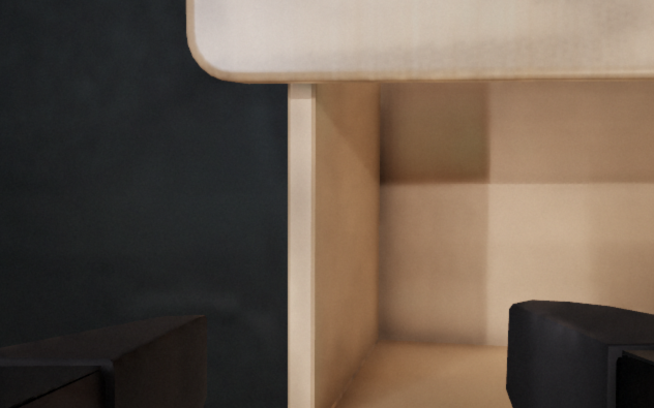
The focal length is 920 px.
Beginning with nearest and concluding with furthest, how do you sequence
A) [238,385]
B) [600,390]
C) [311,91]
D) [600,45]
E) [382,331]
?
[600,390] < [600,45] < [311,91] < [382,331] < [238,385]

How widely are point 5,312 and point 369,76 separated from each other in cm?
19.9

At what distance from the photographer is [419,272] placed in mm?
272

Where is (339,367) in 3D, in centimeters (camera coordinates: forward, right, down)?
(22.0, 0.3, 3.9)

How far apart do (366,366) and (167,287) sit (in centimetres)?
8.8

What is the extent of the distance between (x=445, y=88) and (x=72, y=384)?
0.657 ft

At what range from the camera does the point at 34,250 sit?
31.6 cm

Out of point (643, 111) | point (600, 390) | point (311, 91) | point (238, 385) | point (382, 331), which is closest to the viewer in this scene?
point (600, 390)

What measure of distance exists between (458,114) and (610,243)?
0.184 ft

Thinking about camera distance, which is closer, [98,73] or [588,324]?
[588,324]

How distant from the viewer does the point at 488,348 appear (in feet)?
0.870

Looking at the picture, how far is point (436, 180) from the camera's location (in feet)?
0.879

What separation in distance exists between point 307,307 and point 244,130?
0.116 metres

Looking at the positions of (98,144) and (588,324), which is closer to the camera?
(588,324)

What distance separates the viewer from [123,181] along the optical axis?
1.006 ft

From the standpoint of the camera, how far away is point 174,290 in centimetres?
30.6

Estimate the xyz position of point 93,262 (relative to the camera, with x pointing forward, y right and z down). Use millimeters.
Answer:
(312, -78, 20)

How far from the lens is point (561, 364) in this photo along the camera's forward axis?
9.9 cm

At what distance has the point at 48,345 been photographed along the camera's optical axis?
0.304 feet

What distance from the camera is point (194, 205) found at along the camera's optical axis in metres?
0.302

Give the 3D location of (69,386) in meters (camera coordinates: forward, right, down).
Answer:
(0.078, -0.021, 0.015)

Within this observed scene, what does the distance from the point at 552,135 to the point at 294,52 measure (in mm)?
111

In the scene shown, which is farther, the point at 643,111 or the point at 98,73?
the point at 98,73
